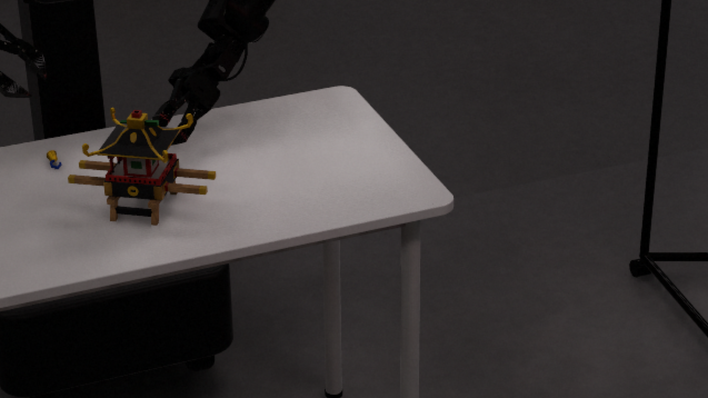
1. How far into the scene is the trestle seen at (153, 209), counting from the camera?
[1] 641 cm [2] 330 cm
2
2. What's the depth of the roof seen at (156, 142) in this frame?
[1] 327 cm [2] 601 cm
1
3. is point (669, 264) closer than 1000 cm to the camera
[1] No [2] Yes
2
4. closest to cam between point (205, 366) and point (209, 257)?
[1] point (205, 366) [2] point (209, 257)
2
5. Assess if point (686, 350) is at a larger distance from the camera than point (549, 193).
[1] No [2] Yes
1
